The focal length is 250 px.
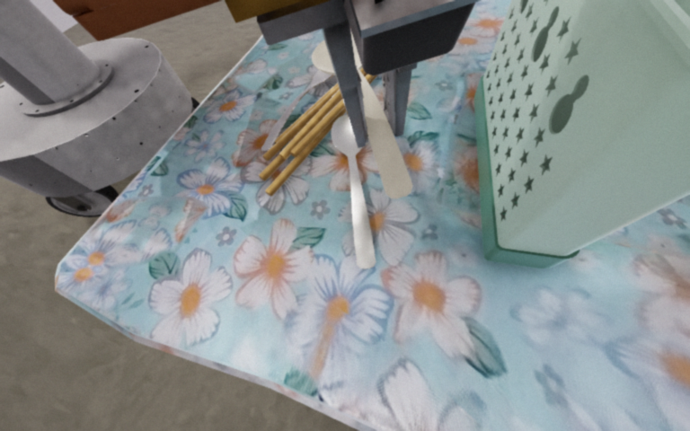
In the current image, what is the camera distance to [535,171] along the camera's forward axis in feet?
0.428

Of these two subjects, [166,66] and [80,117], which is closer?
[80,117]

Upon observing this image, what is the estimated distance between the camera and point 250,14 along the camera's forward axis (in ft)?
0.232

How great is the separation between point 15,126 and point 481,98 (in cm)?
103.9

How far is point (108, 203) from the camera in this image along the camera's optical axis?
84.6 centimetres

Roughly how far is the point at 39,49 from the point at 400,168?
93.0 centimetres

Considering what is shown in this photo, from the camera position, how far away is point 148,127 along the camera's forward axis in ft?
2.200

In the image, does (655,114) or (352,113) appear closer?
(655,114)

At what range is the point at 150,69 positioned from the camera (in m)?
0.693

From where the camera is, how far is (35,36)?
1.849 ft

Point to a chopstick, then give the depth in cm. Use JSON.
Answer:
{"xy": [307, 128], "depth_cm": 26.1}

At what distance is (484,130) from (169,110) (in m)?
0.835

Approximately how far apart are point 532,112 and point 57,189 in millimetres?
998

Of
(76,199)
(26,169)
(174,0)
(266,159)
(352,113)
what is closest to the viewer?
(174,0)

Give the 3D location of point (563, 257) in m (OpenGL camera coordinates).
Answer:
(0.137, -0.026, -0.156)

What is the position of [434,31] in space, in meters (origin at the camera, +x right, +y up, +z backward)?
(0.019, 0.040, -0.054)

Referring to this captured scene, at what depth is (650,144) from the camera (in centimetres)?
8.0

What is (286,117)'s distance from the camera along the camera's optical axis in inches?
10.95
